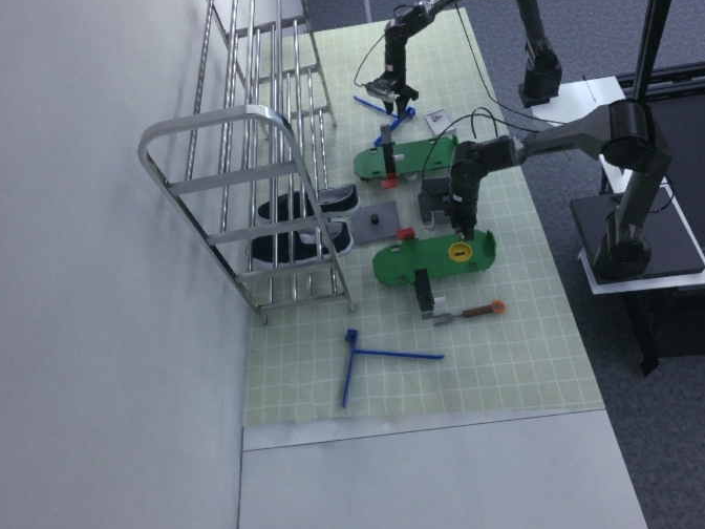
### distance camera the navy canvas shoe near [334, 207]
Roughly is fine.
1.16m

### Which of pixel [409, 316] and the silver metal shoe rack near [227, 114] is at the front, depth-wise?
The silver metal shoe rack near [227, 114]

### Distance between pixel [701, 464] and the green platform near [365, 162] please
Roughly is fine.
1.39m

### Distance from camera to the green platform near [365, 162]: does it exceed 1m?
Yes

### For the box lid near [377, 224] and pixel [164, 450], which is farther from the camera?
The box lid near [377, 224]

